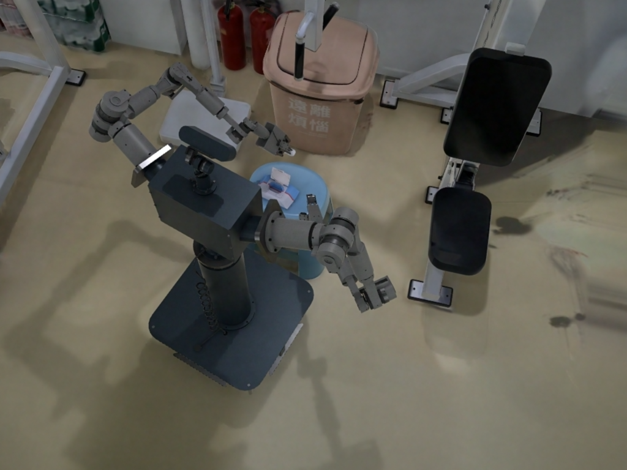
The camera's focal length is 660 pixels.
Input: Need the farther of the red fire extinguisher @ column 231, row 55 and the spot at pixel column 318, row 326 from the camera.
Output: The red fire extinguisher @ column 231, row 55
Input: Along the camera's viewing axis, how much farther is the spot at pixel column 42, row 255 than the spot at pixel column 461, row 267?
Output: 62 cm
Input: Estimate the true distance between the spot at pixel column 56, row 24 and the red fire extinguisher @ column 231, row 55.
Output: 94 cm
Input: Give the depth of the spot at pixel column 56, row 24 relative to the camera.
Output: 349 cm
Input: Roughly how far is the spot at pixel column 622, row 149 from the spot at pixel column 487, row 374 in the actual scene?
Output: 146 cm
